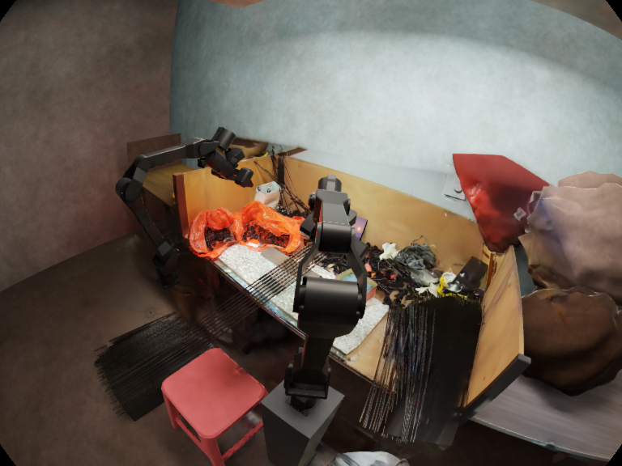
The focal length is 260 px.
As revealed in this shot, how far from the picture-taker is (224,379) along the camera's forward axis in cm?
80.7

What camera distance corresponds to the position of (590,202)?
0.422m

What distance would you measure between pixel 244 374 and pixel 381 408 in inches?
21.47

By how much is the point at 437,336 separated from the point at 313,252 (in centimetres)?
58.4

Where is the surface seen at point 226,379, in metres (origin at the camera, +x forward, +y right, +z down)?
(0.808, -0.309, 0.534)

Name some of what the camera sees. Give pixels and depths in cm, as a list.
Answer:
- red stool [228,391]: 76.3 cm
- grey cloth [404,258]: 98.3 cm

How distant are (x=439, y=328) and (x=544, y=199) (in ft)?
1.660

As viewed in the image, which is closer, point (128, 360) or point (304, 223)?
point (304, 223)

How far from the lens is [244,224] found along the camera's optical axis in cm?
110.1

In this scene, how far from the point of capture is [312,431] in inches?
17.28

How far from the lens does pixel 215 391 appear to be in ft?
2.479

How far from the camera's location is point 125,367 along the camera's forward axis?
1009mm

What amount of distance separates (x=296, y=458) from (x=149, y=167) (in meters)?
0.928

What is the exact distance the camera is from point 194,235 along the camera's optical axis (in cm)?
98.4

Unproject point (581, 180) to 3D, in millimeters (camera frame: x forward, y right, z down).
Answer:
(460, 815, -157)

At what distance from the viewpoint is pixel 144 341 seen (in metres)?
1.272

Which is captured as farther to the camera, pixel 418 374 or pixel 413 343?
pixel 413 343

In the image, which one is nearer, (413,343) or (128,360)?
(413,343)
